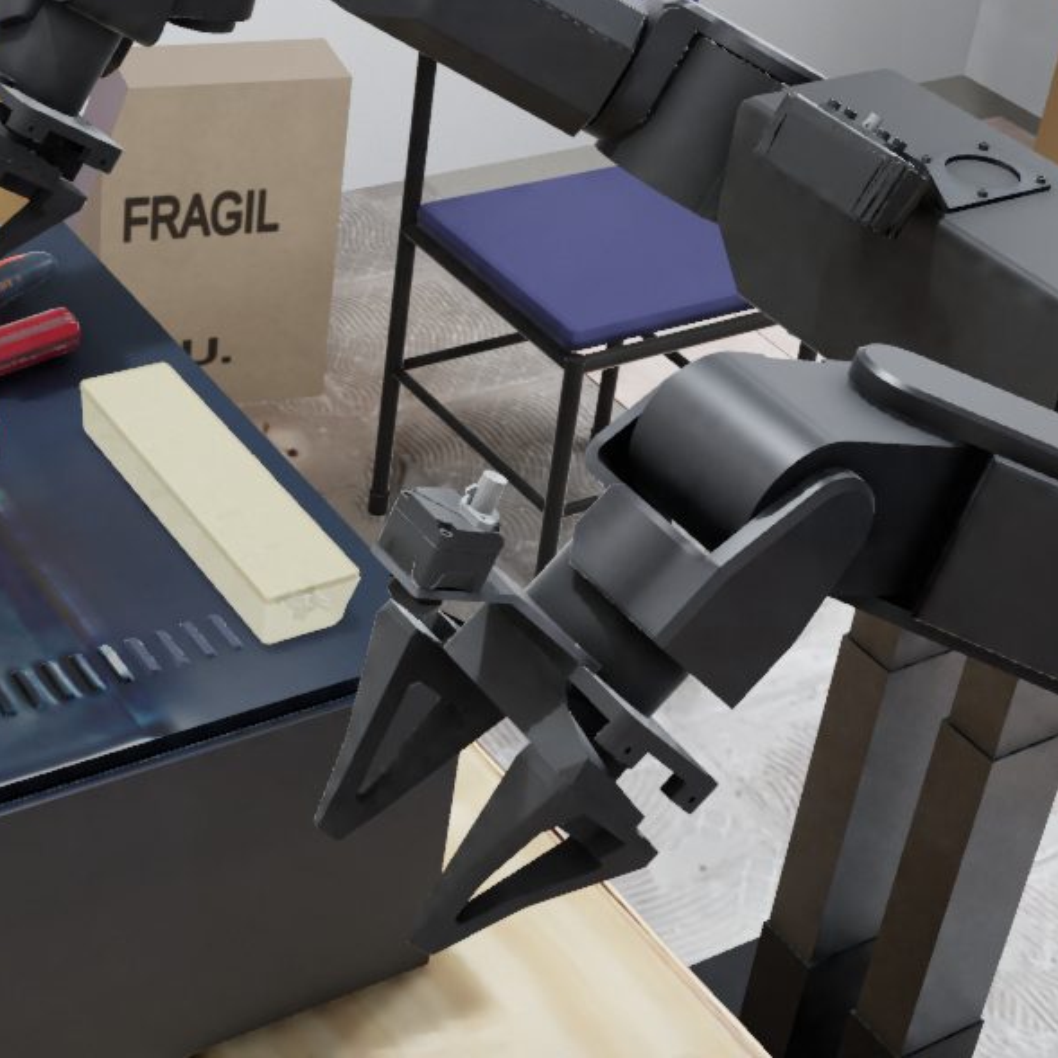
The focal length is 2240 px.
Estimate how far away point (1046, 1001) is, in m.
2.388
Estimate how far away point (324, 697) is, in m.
0.917
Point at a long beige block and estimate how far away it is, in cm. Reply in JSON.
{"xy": [169, 467], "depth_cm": 99.0}
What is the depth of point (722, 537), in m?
0.689
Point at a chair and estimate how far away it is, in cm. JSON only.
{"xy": [563, 275], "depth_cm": 264.5}
